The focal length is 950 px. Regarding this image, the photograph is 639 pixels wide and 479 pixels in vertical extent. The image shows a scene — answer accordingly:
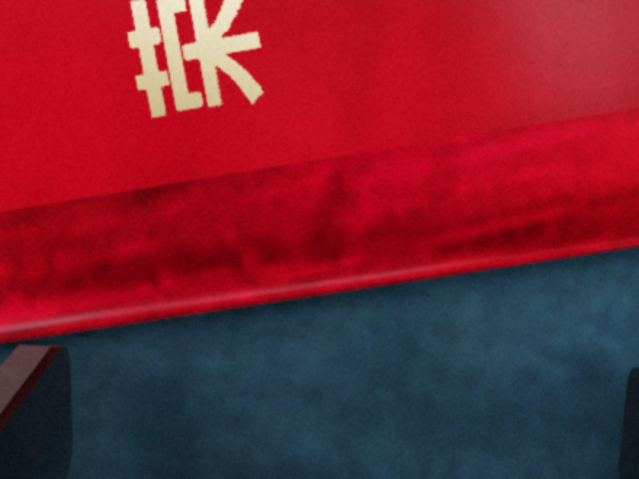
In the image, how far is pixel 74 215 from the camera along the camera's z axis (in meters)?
0.159

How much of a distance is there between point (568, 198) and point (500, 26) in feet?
0.099

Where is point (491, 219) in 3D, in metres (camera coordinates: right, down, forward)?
(0.028, -0.003, 0.158)

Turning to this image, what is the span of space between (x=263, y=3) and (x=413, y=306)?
2.33 inches

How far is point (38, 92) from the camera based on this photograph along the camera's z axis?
15.5 cm

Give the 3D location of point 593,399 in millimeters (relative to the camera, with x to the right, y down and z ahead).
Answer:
(48, 28, 172)

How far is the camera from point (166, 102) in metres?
0.155

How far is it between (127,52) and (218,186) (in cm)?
2.7

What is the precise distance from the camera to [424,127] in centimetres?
15.5

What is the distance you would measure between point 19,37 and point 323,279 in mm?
64

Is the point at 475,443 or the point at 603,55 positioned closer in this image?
the point at 603,55

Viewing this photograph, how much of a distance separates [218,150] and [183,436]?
0.054 metres

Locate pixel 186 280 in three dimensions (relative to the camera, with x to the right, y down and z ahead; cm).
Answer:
(-2.2, 0.7, 16.1)

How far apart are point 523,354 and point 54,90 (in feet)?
0.305

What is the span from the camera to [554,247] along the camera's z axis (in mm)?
160

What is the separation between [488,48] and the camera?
0.502 ft

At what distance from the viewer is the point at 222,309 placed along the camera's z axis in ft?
0.537

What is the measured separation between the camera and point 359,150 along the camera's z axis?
0.156 m

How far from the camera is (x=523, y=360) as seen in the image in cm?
17.1
